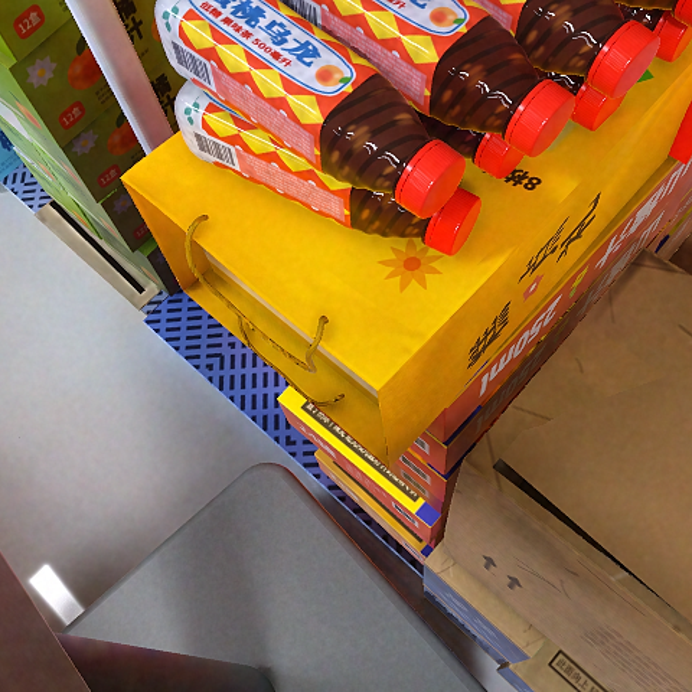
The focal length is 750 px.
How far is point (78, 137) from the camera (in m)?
1.268
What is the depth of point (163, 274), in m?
1.633
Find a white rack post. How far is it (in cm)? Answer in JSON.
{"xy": [118, 54], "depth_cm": 96.2}
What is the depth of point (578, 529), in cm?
95.9
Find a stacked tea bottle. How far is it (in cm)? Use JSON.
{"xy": [276, 56], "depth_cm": 41.2}
